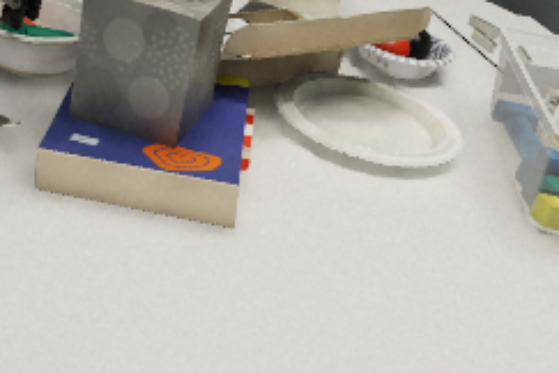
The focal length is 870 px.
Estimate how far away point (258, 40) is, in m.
0.887
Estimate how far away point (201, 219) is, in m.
0.804
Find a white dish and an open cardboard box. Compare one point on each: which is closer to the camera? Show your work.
White dish: pixel (431, 136), depth ≈ 105.0 cm
Open cardboard box: pixel (258, 49), depth ≈ 89.5 cm
Compare the depths: 89.5 < 105.0
Answer: open cardboard box
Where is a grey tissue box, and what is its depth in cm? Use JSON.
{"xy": [134, 77], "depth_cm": 79.0}
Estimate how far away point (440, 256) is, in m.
0.837
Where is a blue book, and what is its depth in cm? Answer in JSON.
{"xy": [203, 164], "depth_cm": 80.2}
